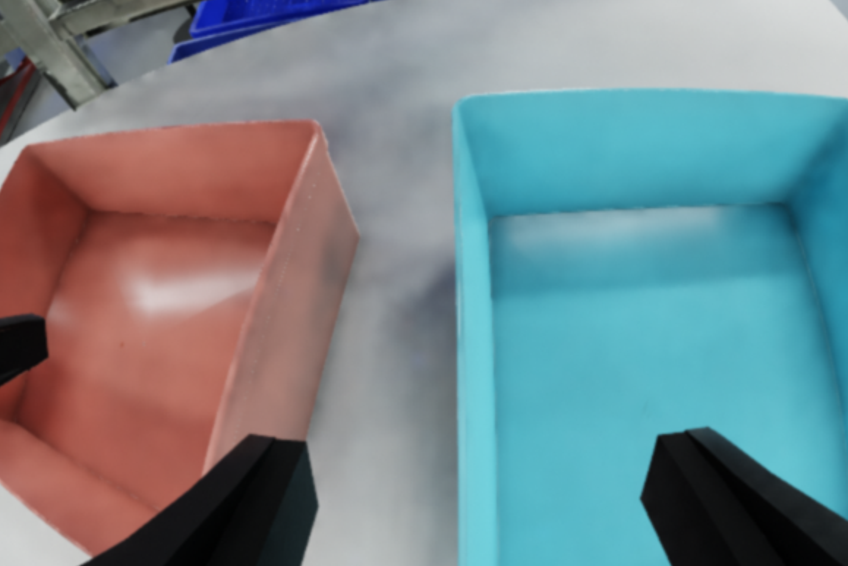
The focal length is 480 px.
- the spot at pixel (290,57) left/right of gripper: left
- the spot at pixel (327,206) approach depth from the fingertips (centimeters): 16.9
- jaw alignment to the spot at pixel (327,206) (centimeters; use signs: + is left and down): [7.1, -2.9]
